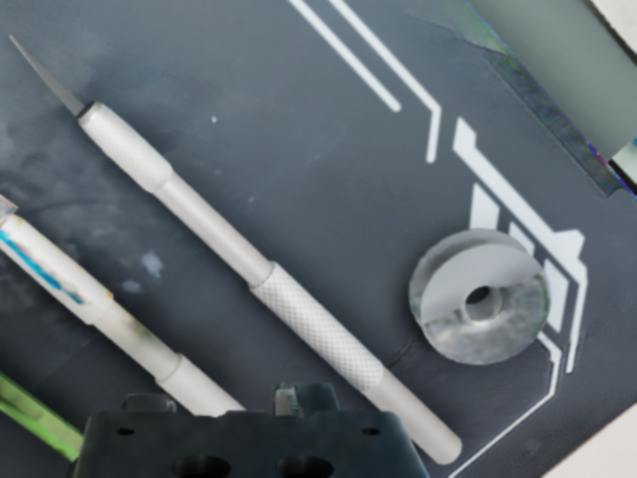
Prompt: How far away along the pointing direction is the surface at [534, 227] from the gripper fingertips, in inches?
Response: 1.5 inches forward.

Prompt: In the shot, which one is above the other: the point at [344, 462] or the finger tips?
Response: In the shot, the finger tips are above the point at [344, 462].

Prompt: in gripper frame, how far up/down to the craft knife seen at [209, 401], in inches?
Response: You'd move 0.4 inches down.

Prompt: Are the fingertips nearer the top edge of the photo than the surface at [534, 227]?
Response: No.

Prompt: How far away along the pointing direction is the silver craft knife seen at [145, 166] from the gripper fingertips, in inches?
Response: 0.7 inches forward.

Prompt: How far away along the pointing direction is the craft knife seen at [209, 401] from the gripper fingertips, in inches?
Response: 1.2 inches forward.

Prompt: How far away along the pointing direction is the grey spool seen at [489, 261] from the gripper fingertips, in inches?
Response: 1.1 inches forward.

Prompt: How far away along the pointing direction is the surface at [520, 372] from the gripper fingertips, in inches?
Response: 1.8 inches forward.

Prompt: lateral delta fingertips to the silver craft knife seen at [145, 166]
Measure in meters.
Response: Just about 0.016 meters left.

